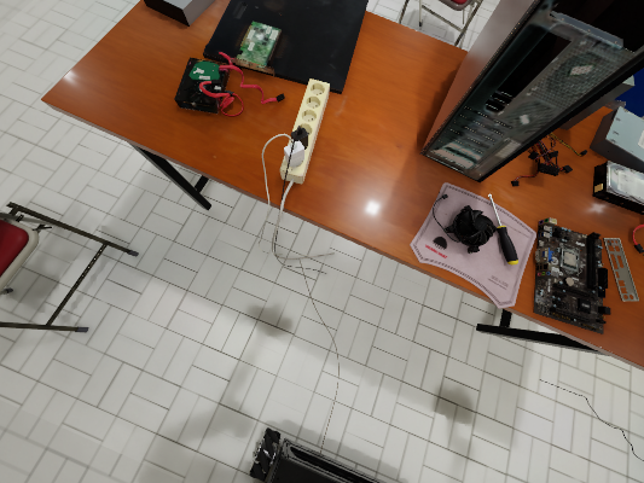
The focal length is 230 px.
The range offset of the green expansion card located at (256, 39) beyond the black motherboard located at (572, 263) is 95 millimeters.
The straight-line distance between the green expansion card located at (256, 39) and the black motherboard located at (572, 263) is 1019 millimeters.
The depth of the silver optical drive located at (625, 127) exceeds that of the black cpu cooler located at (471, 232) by 106 millimeters.
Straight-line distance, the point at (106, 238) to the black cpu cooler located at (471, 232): 1672 millimeters.
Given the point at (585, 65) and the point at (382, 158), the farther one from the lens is the point at (382, 158).
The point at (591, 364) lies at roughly 1232 millimeters from the camera.
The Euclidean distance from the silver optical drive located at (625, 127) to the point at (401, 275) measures 939 millimeters.
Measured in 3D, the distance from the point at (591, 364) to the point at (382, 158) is 1712 millimeters.
